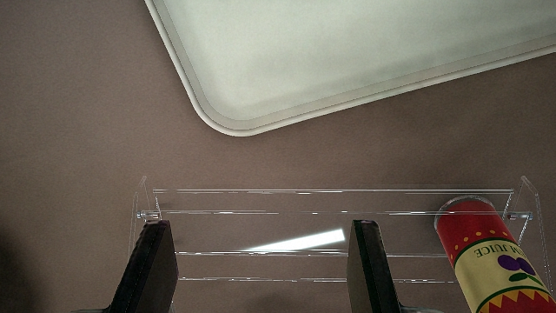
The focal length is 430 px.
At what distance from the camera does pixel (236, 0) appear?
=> I'd say 27.1 cm.
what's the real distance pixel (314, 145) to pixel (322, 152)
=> Around 0.9 cm.
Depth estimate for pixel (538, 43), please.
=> Maybe 27.3 cm.
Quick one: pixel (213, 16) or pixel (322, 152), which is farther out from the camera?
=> Looks like pixel (322, 152).
